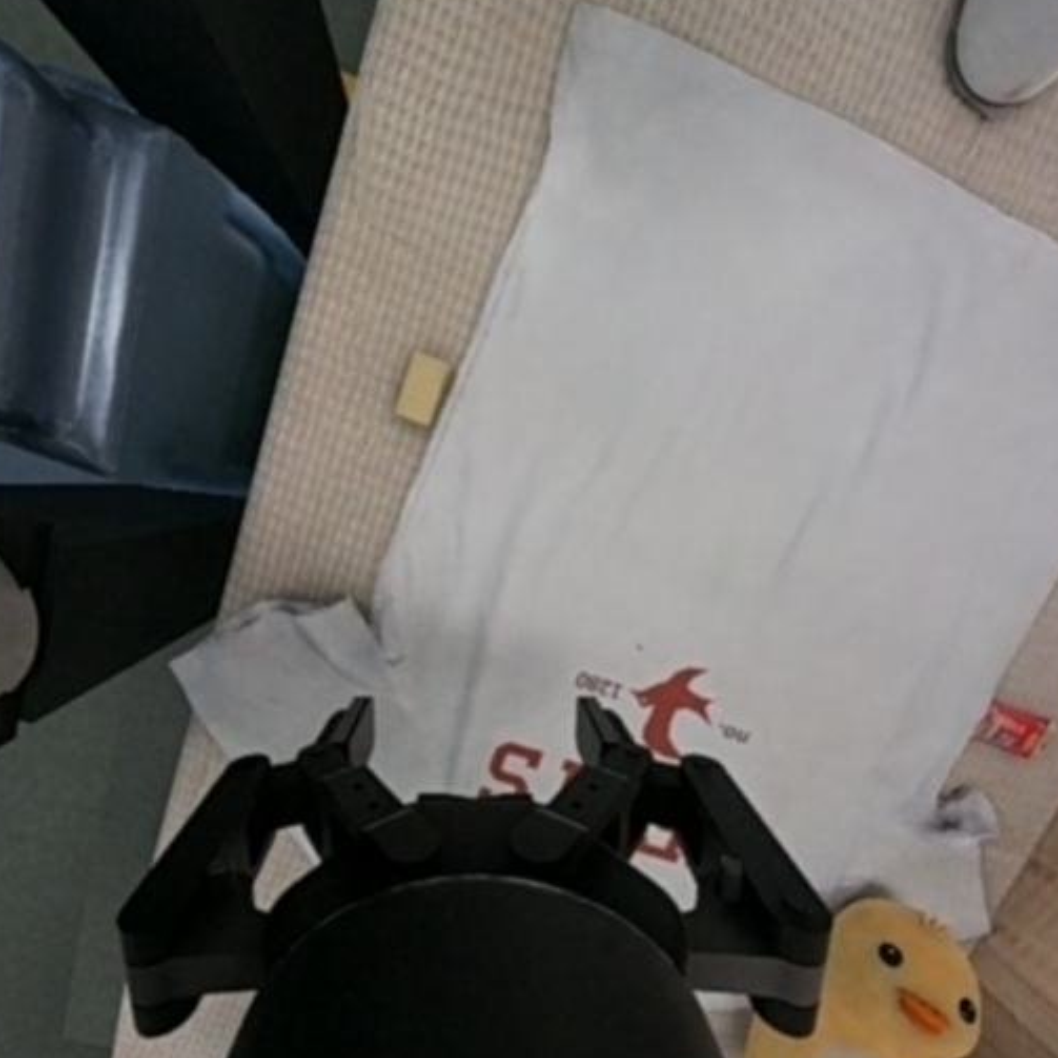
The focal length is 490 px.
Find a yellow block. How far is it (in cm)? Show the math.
Pixel: (432, 375)
Endpoints: (410, 422), (432, 357)
Apparent size = √((432 - 410)² + (422 - 357)²) = 69 px
Physical size ≈ 4.3 cm
Distance = focal length × physical size / apparent size = 490 × 4.3 / 69 = 30.5 cm
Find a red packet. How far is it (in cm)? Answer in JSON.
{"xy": [1010, 737], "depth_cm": 39.3}
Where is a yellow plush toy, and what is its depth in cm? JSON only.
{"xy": [888, 951], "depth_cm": 36.1}
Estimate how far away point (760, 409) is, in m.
0.341
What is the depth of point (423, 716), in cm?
37.5
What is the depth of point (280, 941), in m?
0.089
